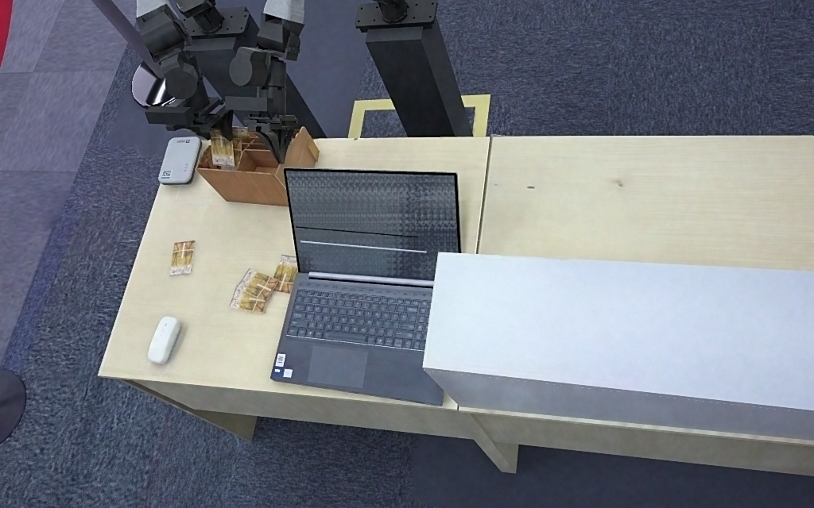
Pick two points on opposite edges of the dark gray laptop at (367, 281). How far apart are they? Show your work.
Real size ≈ 43.5 cm
Opposite edges: (360, 394), (375, 169)
Apparent size = √((375 - 360)² + (394 - 169)²) = 225 px
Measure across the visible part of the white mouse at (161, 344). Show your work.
Real size ≈ 10.0 cm
Opposite edges: (155, 361), (172, 317)
Apparent size = √((172 - 155)² + (361 - 317)²) = 47 px
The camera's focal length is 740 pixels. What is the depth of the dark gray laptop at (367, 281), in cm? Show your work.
Depth = focal length × real size / apparent size = 740 × 43.5 / 225 = 143.1 cm
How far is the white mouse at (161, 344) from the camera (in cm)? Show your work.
Depth = focal length × real size / apparent size = 740 × 10.0 / 47 = 157.4 cm
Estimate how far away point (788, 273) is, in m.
1.081
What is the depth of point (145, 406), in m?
2.416
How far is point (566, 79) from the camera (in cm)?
253.7
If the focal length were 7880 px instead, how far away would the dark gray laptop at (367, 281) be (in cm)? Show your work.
Depth = focal length × real size / apparent size = 7880 × 43.5 / 225 = 1523.5 cm
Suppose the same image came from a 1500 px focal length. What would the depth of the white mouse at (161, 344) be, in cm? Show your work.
Depth = focal length × real size / apparent size = 1500 × 10.0 / 47 = 319.1 cm
